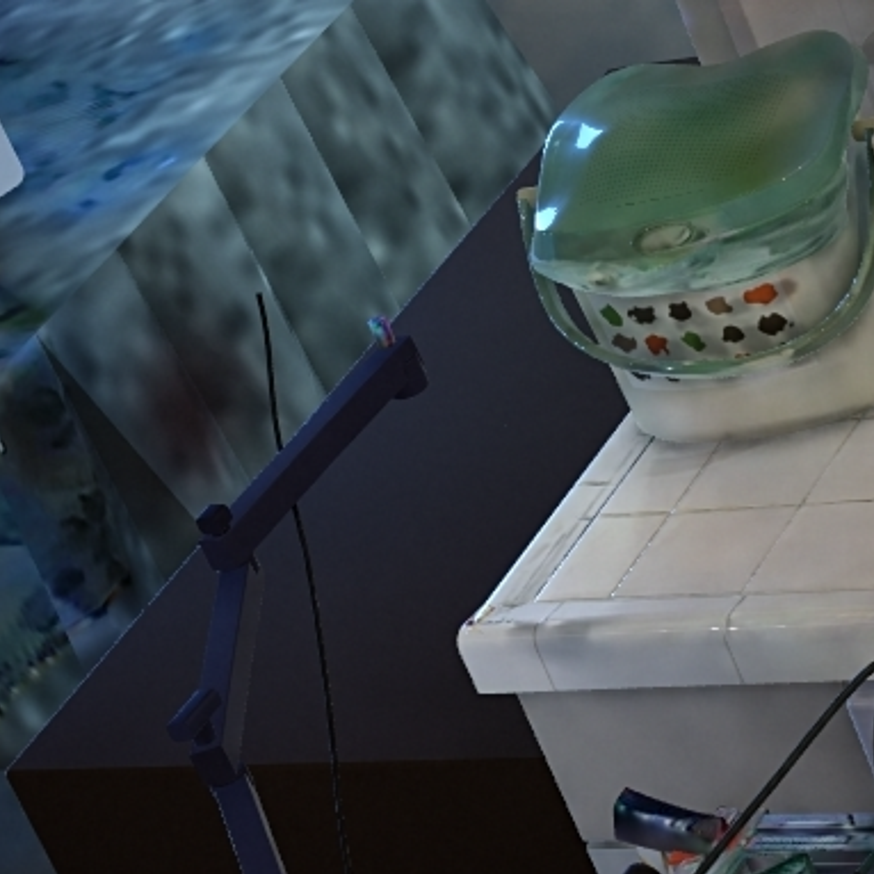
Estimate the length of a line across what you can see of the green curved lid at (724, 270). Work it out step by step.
Physical span ~ 29.0 cm
Edge pixels: (674, 64), (766, 438)
Span in the image = sqrt((766 - 674)**2 + (438 - 64)**2) = 385 px
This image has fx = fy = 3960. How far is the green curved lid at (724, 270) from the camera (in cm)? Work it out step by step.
Distance from the camera = focal length * physical span / span in the image = 3960 * 29.0 / 385 = 298.3 cm
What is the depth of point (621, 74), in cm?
298.8
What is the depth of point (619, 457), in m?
2.977
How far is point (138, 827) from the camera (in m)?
3.387
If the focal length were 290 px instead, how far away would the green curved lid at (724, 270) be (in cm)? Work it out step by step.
Distance from the camera = focal length * physical span / span in the image = 290 * 29.0 / 385 = 21.8 cm
